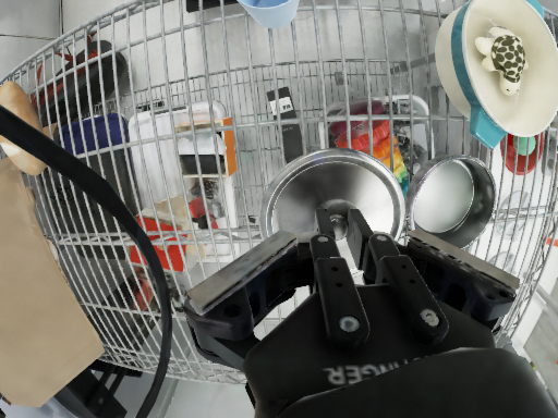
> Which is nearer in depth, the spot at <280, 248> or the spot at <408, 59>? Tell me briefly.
The spot at <280, 248>, by the look of it.
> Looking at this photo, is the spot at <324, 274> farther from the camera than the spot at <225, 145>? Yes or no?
No
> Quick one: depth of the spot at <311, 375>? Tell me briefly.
6.0 cm, roughly.
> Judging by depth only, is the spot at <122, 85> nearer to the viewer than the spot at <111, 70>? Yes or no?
No
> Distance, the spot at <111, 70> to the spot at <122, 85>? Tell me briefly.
Around 19.4 cm.
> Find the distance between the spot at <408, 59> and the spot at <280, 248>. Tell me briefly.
Looks like 20.4 cm.
